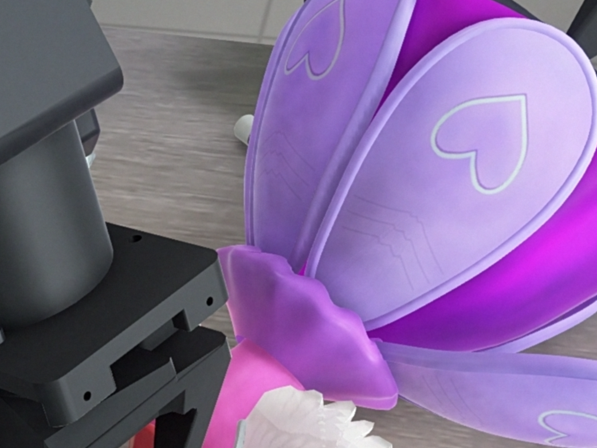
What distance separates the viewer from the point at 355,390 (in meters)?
0.515

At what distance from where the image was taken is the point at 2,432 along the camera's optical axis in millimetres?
431

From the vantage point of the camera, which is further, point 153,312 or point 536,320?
point 536,320

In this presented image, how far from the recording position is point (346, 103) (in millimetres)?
501

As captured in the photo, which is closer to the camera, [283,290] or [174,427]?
[174,427]

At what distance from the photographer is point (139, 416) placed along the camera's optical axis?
1.442ft

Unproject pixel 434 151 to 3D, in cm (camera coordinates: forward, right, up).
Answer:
(48.7, 3.9, 2.1)

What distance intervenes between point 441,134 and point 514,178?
25 mm

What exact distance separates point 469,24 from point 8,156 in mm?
157

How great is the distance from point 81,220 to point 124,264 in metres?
0.021

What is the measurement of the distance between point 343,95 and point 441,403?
97mm

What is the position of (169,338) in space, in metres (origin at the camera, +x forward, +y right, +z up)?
(0.468, -0.036, -0.032)

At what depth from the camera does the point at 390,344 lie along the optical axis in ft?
1.659

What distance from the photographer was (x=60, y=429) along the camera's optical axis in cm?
42.1

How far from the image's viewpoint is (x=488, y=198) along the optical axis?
488mm

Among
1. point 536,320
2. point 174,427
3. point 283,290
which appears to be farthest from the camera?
point 536,320

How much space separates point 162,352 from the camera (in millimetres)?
462
